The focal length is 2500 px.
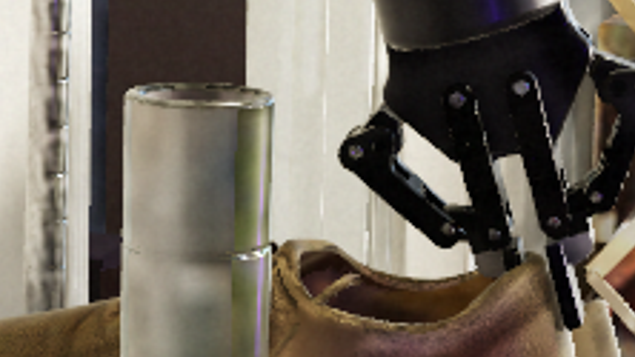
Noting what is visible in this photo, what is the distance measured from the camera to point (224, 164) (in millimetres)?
360

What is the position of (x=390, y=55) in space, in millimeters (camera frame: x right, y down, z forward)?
(28, -48, 975)

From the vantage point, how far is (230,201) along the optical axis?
361 mm

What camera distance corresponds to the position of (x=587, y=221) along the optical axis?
983 millimetres

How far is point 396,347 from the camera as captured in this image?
972mm

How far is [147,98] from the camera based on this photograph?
361 millimetres

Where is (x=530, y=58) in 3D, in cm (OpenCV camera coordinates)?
(8.2, -4.6, 96.7)

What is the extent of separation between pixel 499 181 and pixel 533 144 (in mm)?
25

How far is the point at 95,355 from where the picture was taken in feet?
3.26

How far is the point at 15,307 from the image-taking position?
1.49m

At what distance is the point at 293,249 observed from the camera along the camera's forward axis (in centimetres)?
99.7

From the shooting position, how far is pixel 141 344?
1.202ft

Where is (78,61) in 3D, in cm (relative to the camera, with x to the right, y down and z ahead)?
(-14.6, -7.2, 152.9)
